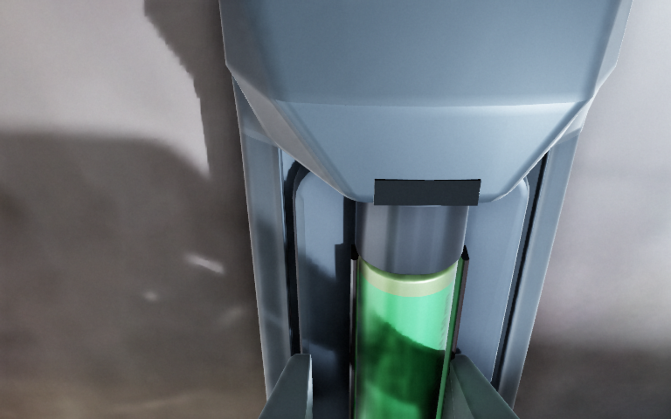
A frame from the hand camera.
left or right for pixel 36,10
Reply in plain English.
To reach pixel 36,10, the hand has to go left.
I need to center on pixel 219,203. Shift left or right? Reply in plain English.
To grasp pixel 219,203, the jaws have to slide left.
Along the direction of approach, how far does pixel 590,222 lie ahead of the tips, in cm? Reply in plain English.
Depth-wise, along the approach, pixel 590,222 lies in front of the fingers by 1.7 centimetres.
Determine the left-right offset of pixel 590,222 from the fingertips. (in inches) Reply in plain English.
The arm's lateral step to align the jaws with pixel 590,222 is 1.5 inches right.
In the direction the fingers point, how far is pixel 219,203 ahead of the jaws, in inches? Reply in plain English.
The remaining forward travel before the fingers are even with pixel 219,203 is 0.7 inches.
